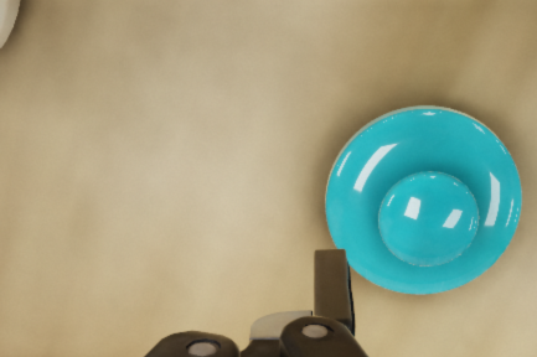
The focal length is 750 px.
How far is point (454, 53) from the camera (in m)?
0.209
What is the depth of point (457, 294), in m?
0.237
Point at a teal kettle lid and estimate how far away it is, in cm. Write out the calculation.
Location: (428, 195)
Edges: (324, 199), (522, 199)
Apparent span = 522 - 324 = 198 px
Physical span ≈ 5.6 cm
Distance from the camera = focal length · physical span / apparent span = 750 · 5.6 / 198 = 21.2 cm
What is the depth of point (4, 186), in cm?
22.4
